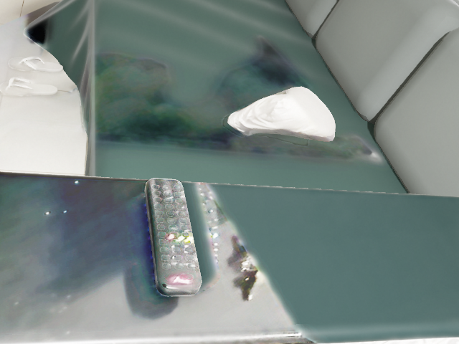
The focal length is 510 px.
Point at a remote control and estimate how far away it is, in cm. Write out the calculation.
Position in the image: (168, 251)
Opposite edges: (150, 239), (192, 234)
Size in the image = sqrt((192 - 150)^2 + (239 - 234)^2) = 42 px
Physical size: about 4.6 cm
Distance from the camera = focal length * physical size / size in the image = 510 * 4.6 / 42 = 55.9 cm
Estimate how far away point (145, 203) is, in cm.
59.3
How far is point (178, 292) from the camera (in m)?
0.505
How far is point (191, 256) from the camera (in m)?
0.530
